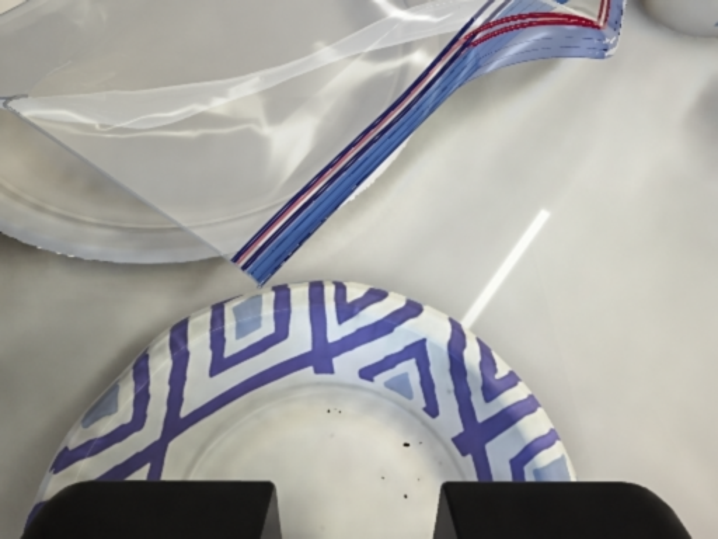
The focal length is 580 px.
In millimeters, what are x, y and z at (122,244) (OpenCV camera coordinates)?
(-85, -9, 208)

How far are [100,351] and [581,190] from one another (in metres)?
0.205

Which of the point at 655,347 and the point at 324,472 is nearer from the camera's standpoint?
the point at 324,472

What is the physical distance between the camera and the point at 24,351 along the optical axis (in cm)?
21.1

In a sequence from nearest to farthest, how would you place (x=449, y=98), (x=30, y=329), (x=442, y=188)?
(x=30, y=329)
(x=442, y=188)
(x=449, y=98)

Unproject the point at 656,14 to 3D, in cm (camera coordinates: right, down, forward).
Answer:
(15.3, -13.0, 29.8)

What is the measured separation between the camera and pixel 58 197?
0.228 m

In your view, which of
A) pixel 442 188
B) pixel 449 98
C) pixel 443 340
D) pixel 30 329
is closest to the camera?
pixel 443 340

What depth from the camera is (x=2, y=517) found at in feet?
0.612

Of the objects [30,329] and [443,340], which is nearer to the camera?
[443,340]

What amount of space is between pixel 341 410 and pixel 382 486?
29 mm

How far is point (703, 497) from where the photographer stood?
19.8cm

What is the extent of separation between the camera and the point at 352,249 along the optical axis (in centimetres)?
23.5

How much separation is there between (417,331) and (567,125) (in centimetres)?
14.4

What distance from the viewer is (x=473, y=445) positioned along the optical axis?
186 millimetres

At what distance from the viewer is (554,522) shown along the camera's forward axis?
0.047 metres

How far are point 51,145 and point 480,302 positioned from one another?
0.632ft

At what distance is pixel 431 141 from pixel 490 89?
0.044 metres

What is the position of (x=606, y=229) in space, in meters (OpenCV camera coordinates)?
(0.104, -0.017, 0.244)

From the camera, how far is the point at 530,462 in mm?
168

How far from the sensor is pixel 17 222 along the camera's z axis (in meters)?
0.210

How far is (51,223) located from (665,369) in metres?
0.233

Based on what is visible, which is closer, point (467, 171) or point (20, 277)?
point (20, 277)
